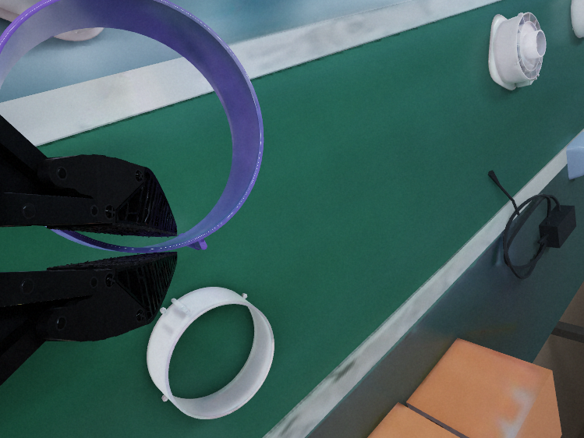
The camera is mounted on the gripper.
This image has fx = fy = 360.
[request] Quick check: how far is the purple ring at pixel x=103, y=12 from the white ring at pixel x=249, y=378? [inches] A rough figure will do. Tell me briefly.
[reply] My estimate is 14 in.
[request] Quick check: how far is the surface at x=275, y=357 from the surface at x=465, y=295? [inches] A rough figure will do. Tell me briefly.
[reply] My estimate is 18 in.
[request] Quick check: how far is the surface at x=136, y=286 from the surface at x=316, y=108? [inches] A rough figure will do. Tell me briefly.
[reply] My estimate is 15 in.
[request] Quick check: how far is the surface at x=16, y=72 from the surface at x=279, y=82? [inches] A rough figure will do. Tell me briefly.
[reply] My estimate is 10 in.
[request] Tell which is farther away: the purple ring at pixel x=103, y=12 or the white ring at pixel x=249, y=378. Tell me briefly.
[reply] The white ring is the more distant one.
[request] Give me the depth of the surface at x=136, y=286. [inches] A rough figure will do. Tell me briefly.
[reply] It's 6 in away.
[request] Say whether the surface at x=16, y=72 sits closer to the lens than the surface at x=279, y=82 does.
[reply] Yes.
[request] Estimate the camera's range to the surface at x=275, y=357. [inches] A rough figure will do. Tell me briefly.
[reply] Maybe 18 in.
